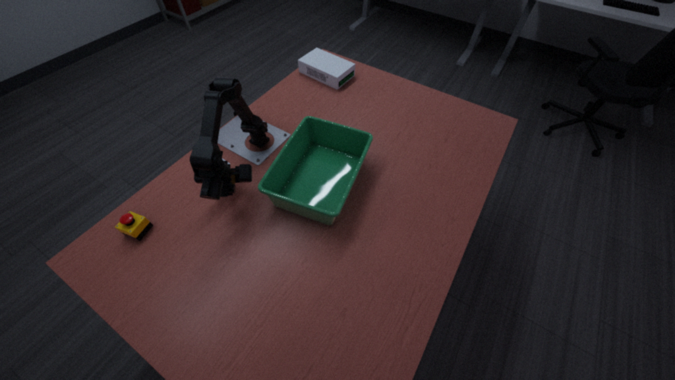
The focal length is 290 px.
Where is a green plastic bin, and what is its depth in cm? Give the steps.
Pixel: (301, 179)
Edge pixels: (280, 150), (353, 183)
Size in the image = sqrt((353 - 280)^2 + (183 - 150)^2) = 80 px
Real size ≈ 30.1 cm
Distance from the camera = focal length * real size / size in the image = 290 * 30.1 / 80 = 109.1 cm
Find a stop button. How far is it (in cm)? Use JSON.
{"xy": [138, 227], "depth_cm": 97.1}
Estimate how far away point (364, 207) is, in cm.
109.1
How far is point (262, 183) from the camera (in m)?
0.989
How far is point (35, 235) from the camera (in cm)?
180.2
